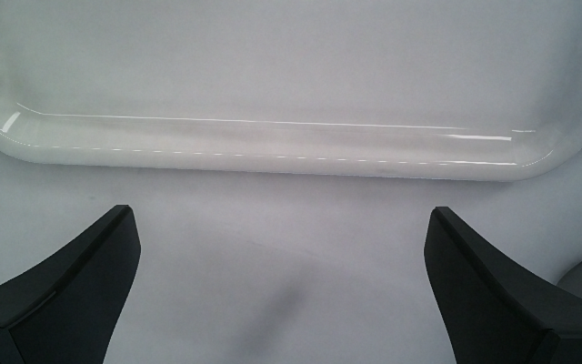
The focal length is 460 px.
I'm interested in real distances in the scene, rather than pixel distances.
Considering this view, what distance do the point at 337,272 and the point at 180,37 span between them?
0.432 feet

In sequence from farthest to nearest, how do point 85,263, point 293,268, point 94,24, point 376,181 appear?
point 293,268 > point 376,181 > point 94,24 > point 85,263

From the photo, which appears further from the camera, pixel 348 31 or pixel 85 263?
pixel 348 31

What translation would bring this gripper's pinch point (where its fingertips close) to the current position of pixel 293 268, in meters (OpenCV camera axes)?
(0.004, 0.025, 0.067)

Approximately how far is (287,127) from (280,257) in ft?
0.235

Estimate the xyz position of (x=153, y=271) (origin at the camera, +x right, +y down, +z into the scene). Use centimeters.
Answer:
(-6.8, 4.4, 22.6)

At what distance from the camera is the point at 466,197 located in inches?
8.09

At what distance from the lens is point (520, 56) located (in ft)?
0.556

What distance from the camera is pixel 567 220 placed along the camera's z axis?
0.700 feet

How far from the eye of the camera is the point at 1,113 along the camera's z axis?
17.1cm

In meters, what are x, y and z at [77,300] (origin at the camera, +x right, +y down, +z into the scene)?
(-0.054, 0.030, 0.117)

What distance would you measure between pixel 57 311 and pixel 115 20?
10.2 centimetres

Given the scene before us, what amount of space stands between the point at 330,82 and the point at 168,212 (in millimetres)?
93

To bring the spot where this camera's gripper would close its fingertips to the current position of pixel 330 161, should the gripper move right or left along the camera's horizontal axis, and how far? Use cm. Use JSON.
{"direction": "right", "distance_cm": 1.9}

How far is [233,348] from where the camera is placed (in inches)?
10.13

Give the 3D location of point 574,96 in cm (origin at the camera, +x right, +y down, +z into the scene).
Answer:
(10.5, -3.2, 17.0)

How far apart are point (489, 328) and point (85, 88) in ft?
0.515

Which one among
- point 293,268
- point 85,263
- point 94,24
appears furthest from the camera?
point 293,268

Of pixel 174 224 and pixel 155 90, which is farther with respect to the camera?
pixel 174 224

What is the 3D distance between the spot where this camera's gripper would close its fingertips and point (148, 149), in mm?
61

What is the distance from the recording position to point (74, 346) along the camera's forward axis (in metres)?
0.115

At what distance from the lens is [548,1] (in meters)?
0.159

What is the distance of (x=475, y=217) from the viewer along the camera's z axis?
211 millimetres

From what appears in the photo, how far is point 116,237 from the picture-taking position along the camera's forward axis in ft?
0.461

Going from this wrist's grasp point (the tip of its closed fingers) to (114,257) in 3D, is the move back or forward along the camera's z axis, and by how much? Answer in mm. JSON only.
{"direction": "back", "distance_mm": 20}

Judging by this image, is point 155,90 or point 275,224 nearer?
point 155,90
